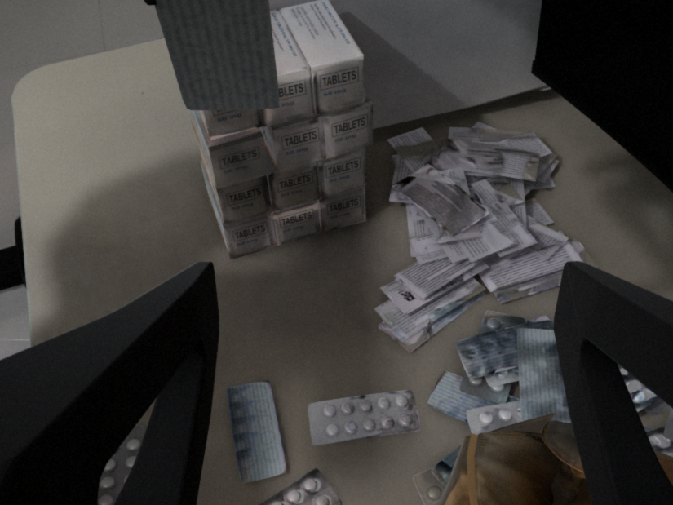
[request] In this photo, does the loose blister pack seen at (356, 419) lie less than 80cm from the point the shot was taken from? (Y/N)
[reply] Y
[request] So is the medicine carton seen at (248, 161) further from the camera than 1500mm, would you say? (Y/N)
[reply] N
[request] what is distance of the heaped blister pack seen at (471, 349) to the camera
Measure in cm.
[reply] About 58.0cm
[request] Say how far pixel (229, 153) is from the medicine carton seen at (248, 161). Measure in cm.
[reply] About 1.9cm
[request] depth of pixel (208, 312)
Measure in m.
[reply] About 0.126m
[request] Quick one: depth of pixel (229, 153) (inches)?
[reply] About 22.8in
